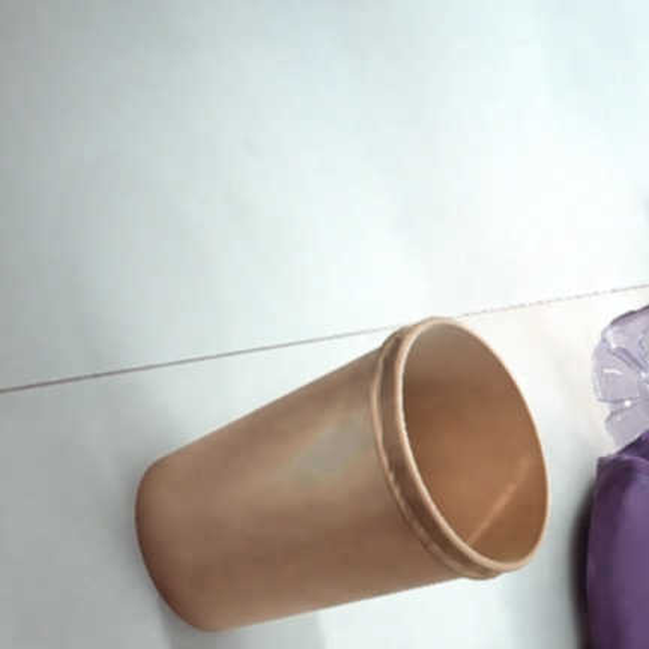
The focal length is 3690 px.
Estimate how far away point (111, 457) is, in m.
1.027
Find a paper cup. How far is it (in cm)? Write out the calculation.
Position in the image: (437, 403)
Opposite edges: (141, 554), (536, 422)
Size in the image = √((536 − 141)² + (554 − 422)²) = 416 px
True size ≈ 11.6 cm
Distance from the camera = focal length × true size / size in the image = 3690 × 11.6 / 416 = 102.9 cm
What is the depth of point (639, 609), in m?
1.190
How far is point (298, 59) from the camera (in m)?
1.179
